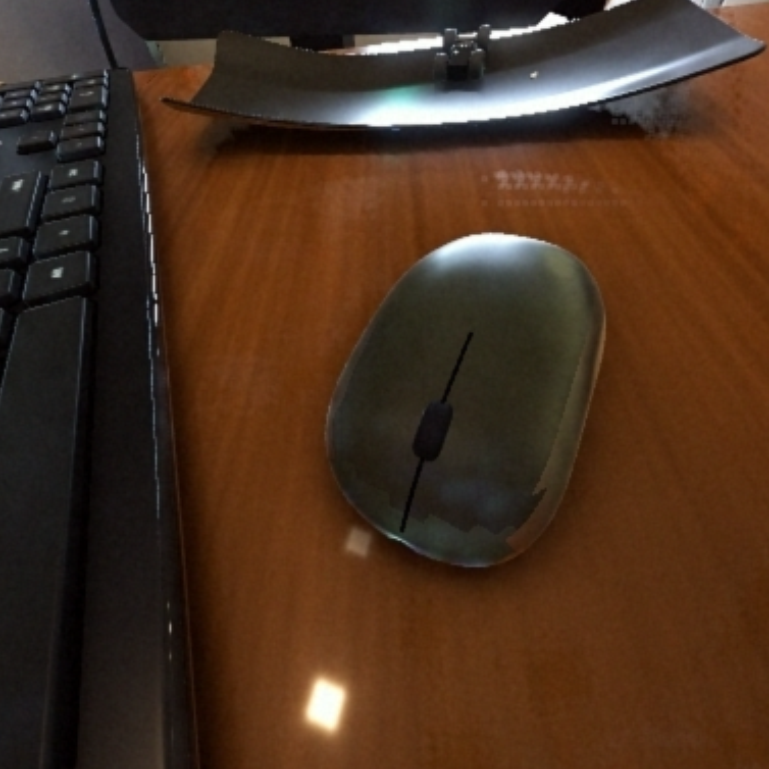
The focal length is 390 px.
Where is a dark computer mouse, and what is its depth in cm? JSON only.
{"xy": [474, 390], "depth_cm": 7.4}
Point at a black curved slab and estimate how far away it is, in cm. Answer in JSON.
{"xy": [355, 98], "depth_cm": 22.9}
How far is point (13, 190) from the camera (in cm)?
15.7
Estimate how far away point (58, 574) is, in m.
0.07
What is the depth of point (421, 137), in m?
0.20
